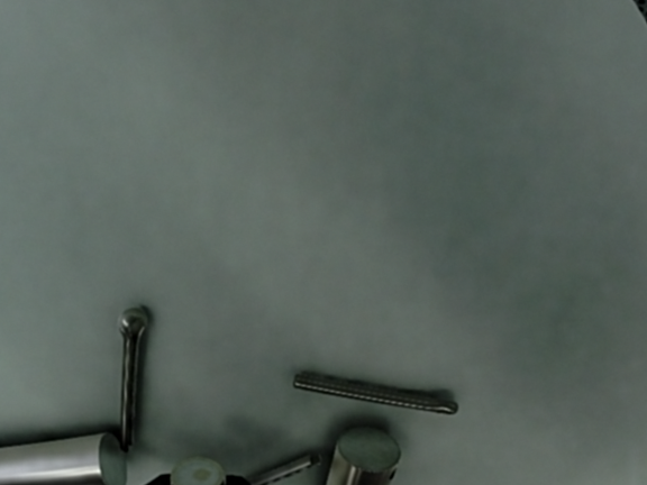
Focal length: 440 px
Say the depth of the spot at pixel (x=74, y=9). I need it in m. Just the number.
0.077
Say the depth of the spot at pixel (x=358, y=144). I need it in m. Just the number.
0.098
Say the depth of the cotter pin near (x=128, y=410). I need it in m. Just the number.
0.110
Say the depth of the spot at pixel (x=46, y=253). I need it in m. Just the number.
0.095
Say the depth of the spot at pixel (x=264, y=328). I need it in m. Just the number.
0.111
